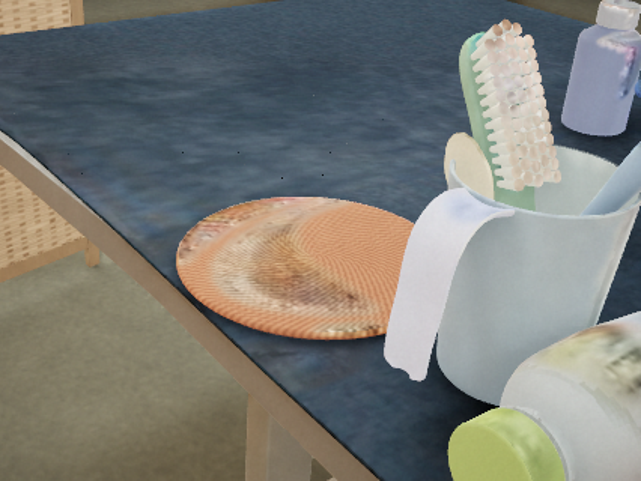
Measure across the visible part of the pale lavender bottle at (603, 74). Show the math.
Actual span ≈ 8.5 cm
Edge pixels: (591, 134), (614, 28)
Span in the image = √((614 - 591)² + (134 - 28)²) = 108 px
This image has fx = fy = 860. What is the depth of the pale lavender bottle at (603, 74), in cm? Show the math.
Depth = focal length × actual span / span in the image = 860 × 8.5 / 108 = 67.7 cm
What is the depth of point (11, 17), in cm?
155.7
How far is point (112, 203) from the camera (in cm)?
56.2
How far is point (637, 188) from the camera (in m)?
0.349
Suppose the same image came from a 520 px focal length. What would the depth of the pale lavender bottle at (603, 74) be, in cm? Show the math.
Depth = focal length × actual span / span in the image = 520 × 8.5 / 108 = 40.9 cm
